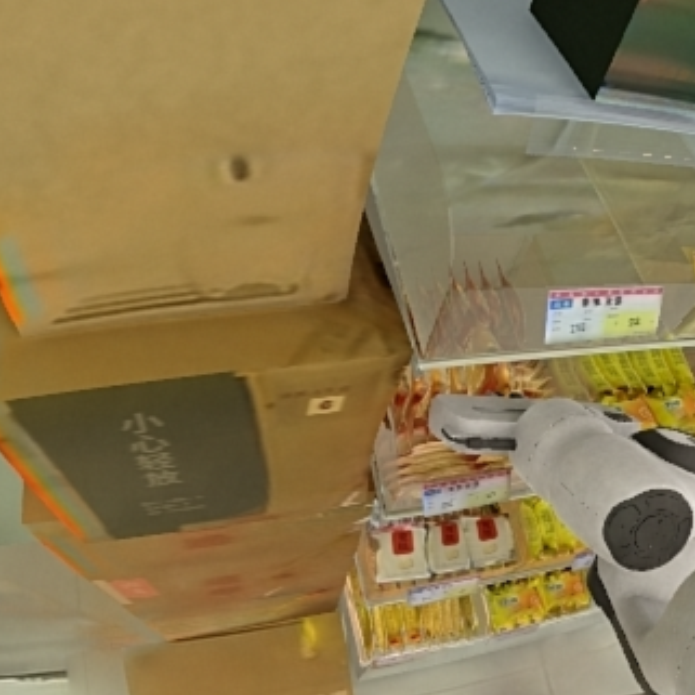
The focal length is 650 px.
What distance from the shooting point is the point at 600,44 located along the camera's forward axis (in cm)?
31.6

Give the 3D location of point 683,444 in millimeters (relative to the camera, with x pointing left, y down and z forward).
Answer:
(-266, 74, 464)

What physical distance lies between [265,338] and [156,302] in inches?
3.59

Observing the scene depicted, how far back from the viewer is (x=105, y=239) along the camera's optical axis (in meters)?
0.435

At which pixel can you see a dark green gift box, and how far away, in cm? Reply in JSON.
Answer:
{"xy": [678, 20], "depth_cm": 28.5}

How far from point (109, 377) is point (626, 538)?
1.314 ft

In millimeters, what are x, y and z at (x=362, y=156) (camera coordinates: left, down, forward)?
(-8, -125, 416)

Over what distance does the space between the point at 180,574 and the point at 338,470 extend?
0.515 meters

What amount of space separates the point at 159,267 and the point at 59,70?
17.7 cm

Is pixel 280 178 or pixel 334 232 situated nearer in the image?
pixel 280 178

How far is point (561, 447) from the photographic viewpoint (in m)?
0.496

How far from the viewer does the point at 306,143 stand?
1.318 feet

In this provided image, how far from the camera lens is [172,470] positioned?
62.2 cm

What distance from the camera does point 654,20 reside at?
28.5cm

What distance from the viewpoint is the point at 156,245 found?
0.451 metres

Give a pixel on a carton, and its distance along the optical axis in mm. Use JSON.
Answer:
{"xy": [182, 16], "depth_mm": 313}

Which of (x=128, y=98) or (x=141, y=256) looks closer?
(x=128, y=98)

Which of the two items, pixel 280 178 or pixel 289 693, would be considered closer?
pixel 280 178

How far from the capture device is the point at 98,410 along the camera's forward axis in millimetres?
500
